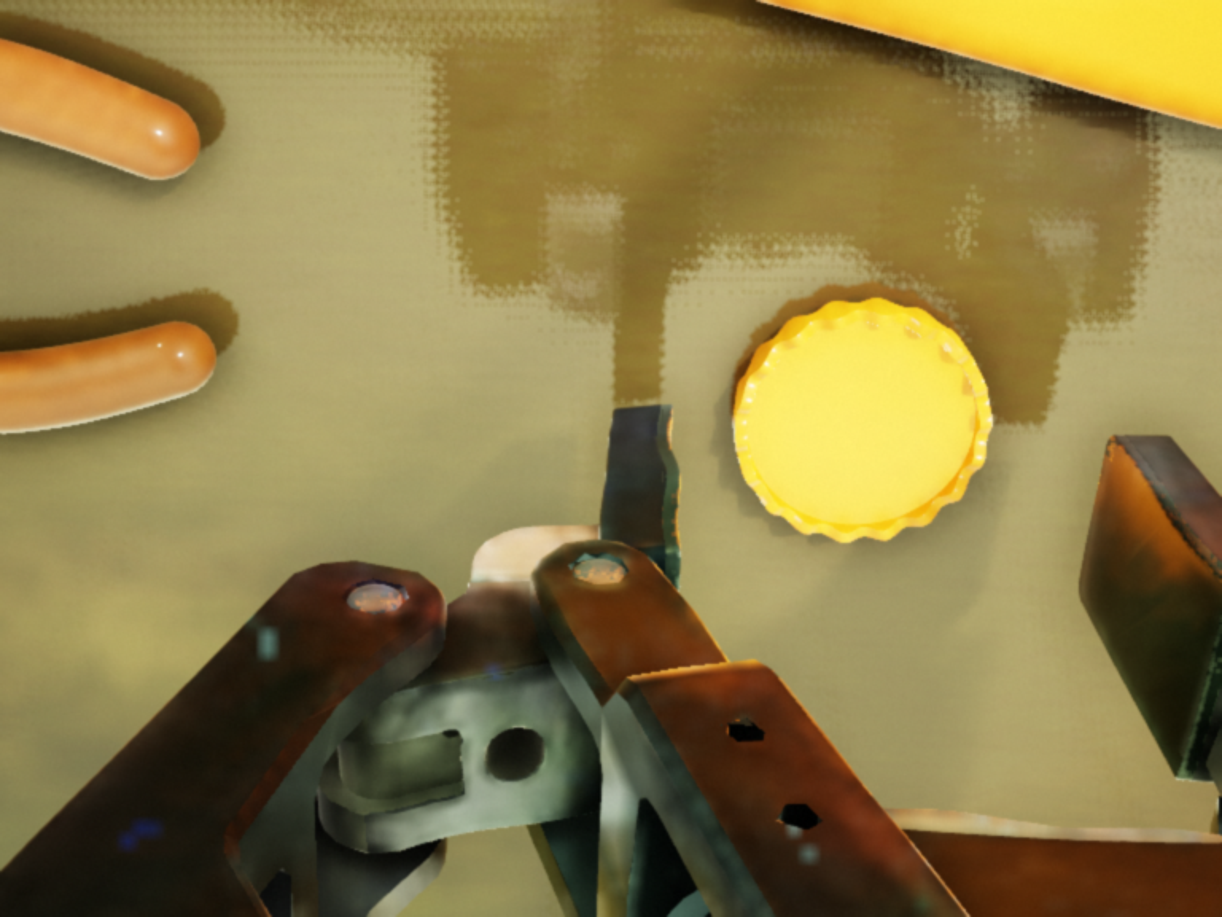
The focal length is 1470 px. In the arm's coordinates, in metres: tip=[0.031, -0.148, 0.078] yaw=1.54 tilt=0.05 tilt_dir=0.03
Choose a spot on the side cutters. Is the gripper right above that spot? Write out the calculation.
Side cutters: pixel (81, 121)
Going straight down, the gripper lands at: (860, 433)
Error right in the image ~ -0.091 m
Error up in the image ~ 0.037 m
Image right, in the arm's axes = (cos(yaw), sin(yaw)) = (cos(1.54), sin(1.54)) = (0.031, 1.000)
Image up, in the arm's axes = (-sin(yaw), cos(yaw)) = (-1.000, 0.031)
Move = error right * image right + error up * image up = -0.091 * (0.031, 1.000) + 0.037 * (-1.000, 0.031) = (-0.040, -0.090) m
Goal = tip + move = (0.031, -0.148) + (-0.040, -0.090) = (-0.009, -0.238) m
Length of the move = sqrt((-0.040)**2 + (-0.090)**2) = 0.098 m
Lined up (within 0.02 m)? 0.098 >= 0.02, so no
